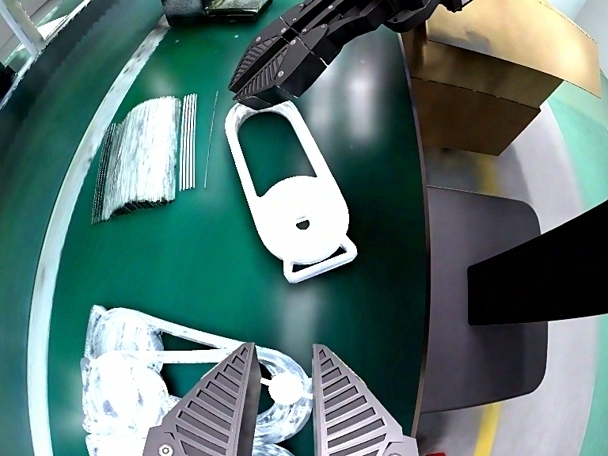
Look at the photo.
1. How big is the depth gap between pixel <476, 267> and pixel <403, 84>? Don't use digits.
thirty centimetres
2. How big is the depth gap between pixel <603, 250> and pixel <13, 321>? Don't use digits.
three centimetres
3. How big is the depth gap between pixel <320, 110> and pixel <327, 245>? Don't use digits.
five centimetres
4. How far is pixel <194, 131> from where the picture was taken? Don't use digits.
twenty-three centimetres
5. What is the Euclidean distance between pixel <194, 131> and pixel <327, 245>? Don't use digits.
sixteen centimetres
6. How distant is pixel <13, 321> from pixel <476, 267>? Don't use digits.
eighty-two centimetres
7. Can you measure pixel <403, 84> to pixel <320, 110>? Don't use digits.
ten centimetres
